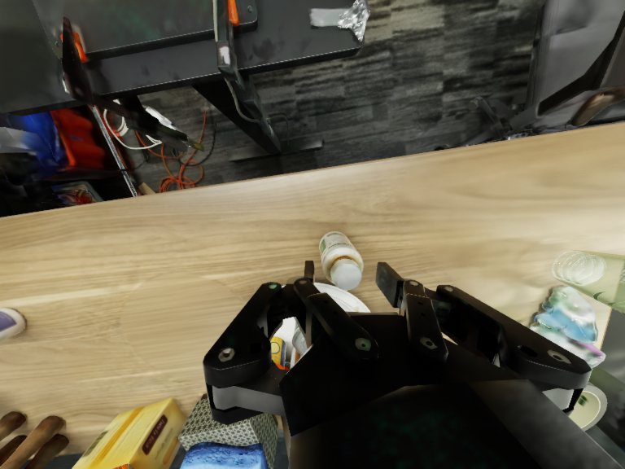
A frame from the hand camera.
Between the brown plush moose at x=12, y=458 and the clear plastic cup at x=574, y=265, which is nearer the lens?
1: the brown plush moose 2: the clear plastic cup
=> 2
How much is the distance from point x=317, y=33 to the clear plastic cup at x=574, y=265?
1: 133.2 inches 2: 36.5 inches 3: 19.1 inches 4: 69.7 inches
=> 3
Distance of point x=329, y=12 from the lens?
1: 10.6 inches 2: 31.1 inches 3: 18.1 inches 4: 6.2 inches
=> 1
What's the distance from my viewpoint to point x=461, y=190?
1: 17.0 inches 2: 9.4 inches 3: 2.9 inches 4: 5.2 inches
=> 2
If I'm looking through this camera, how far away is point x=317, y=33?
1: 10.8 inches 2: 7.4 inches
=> 1
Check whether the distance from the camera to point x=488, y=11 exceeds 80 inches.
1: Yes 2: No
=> 2
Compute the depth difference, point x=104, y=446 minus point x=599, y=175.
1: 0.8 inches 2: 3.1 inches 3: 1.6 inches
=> 3
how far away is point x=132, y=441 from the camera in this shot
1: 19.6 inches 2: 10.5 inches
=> 2
